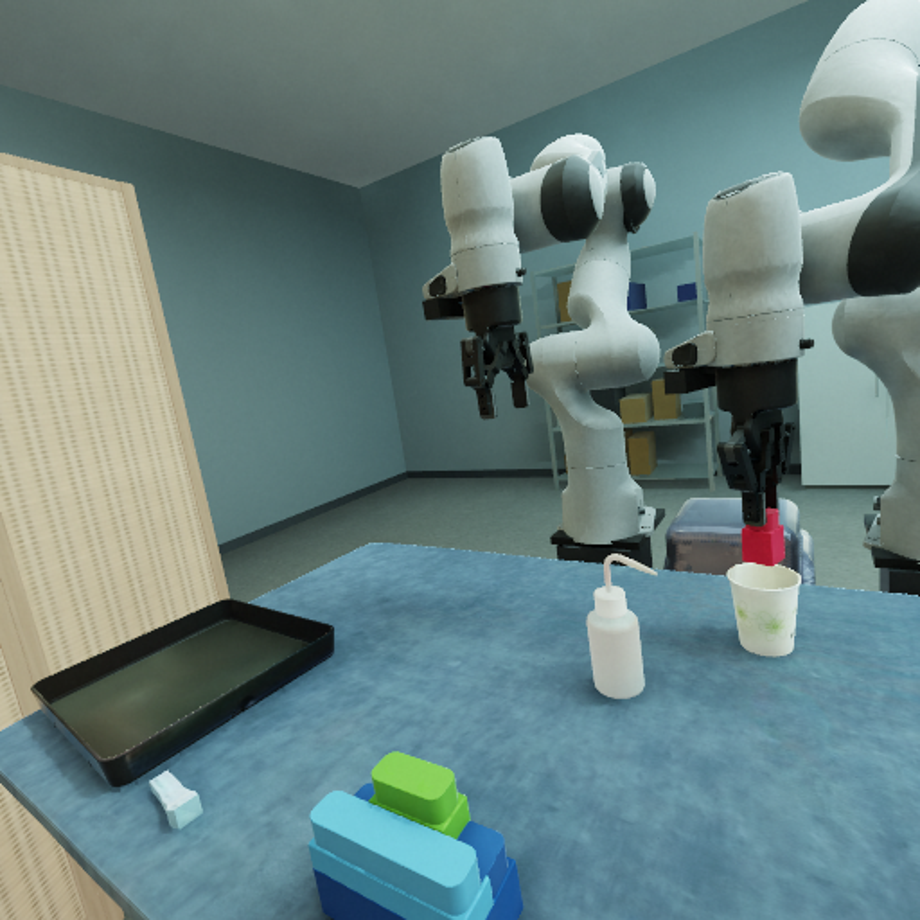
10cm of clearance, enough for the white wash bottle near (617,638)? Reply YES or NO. YES
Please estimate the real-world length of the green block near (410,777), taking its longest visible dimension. Approximately 7.2cm.
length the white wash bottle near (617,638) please Somewhere around 8.5cm.
